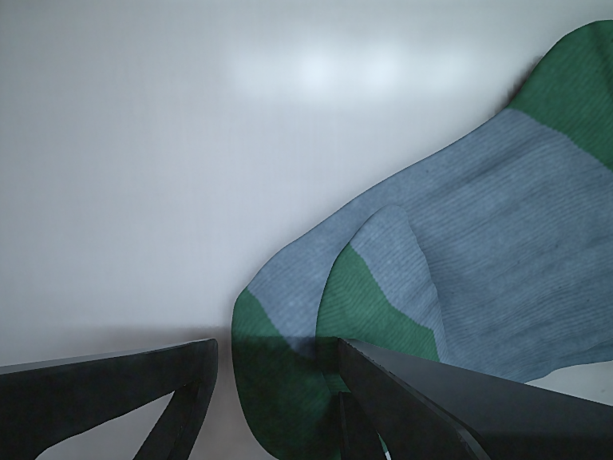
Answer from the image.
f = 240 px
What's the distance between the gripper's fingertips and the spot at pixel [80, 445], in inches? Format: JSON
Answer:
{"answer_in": 4.0}
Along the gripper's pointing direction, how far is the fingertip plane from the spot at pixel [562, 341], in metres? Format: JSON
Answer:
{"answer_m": 0.006}
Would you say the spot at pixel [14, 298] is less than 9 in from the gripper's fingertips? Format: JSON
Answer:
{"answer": true}
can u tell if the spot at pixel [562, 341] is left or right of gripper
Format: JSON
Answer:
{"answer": "right"}
